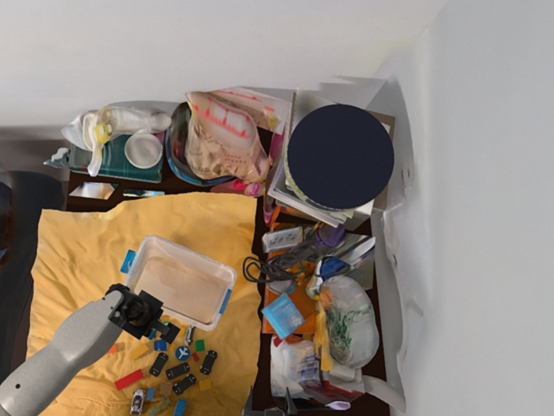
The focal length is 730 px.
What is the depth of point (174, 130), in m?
2.00
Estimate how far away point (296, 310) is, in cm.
193.0
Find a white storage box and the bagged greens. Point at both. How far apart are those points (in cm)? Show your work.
White storage box: at (198, 299), depth ≈ 203.7 cm
Bagged greens: at (362, 335), depth ≈ 186.6 cm
Offset across the image ≈ 44.5 cm
Depth offset = 203.7 - 186.6 = 17.1 cm
Distance = sqrt(offset across the image^2 + depth offset^2) = sqrt(44.5^2 + 17.1^2) = 47.7 cm
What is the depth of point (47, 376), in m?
1.53
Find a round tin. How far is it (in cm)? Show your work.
Pixel: (336, 140)
Edge pixels: (299, 198), (377, 120)
Span in the image = sqrt((377 - 299)^2 + (198 - 120)^2) = 110 px
True span ≈ 26.8 cm
Distance = focal length * true span / span in the image = 730 * 26.8 / 110 = 177.9 cm
